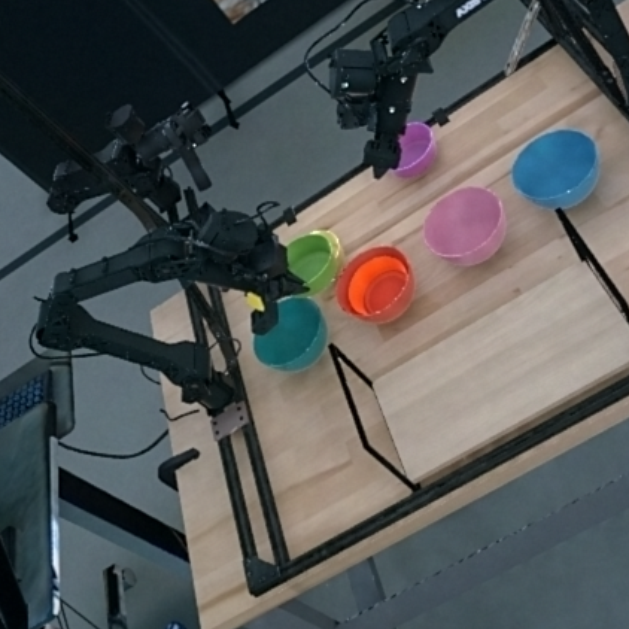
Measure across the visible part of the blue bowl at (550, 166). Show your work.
Physical span ≈ 15.2 cm
Opposite edges: (511, 169), (599, 169)
Apparent span = 599 − 511 = 88 px
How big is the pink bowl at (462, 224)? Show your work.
Physical span ≈ 15.1 cm
Opposite edges: (423, 225), (506, 225)
Apparent span = 506 − 423 = 83 px
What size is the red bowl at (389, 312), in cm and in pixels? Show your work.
Physical span ≈ 14.5 cm
Opposite edges: (349, 314), (406, 257)
Apparent span = √((406 − 349)² + (314 − 257)²) = 81 px
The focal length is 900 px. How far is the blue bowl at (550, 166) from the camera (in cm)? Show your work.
Distance = focal length × physical span ÷ apparent span = 900 × 15.2 ÷ 88 = 155.5 cm
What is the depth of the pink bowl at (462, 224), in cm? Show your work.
Distance = focal length × physical span ÷ apparent span = 900 × 15.1 ÷ 83 = 163.7 cm
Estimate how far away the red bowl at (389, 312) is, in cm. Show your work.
Distance = focal length × physical span ÷ apparent span = 900 × 14.5 ÷ 81 = 161.1 cm
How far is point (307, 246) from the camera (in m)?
1.567
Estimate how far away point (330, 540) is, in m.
1.414
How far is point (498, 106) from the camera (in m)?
1.759
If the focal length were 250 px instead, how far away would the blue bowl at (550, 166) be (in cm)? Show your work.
Distance = focal length × physical span ÷ apparent span = 250 × 15.2 ÷ 88 = 43.2 cm
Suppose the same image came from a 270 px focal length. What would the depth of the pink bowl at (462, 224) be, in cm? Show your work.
Distance = focal length × physical span ÷ apparent span = 270 × 15.1 ÷ 83 = 49.1 cm
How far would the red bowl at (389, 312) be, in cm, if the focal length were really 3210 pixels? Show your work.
Distance = focal length × physical span ÷ apparent span = 3210 × 14.5 ÷ 81 = 574.6 cm
